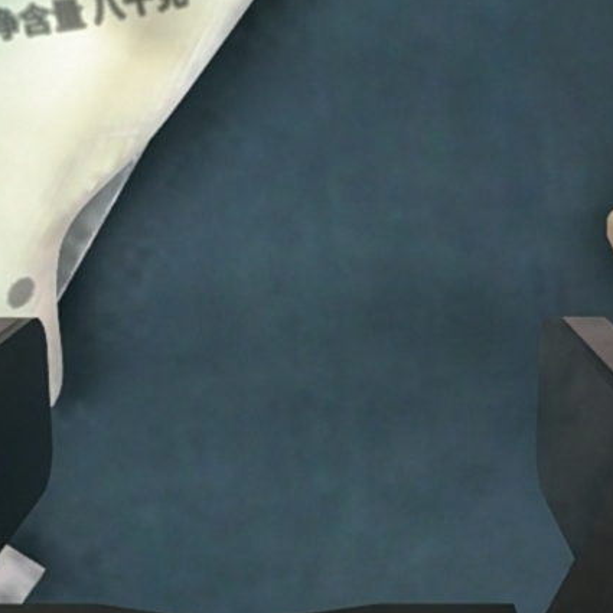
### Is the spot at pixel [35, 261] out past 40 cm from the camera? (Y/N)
N

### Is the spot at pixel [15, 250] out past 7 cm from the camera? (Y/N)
Y

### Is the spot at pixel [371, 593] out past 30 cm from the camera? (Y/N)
N

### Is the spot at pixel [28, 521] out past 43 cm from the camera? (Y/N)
N

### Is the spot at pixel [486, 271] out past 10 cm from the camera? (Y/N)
Y

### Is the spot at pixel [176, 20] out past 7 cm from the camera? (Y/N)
Y

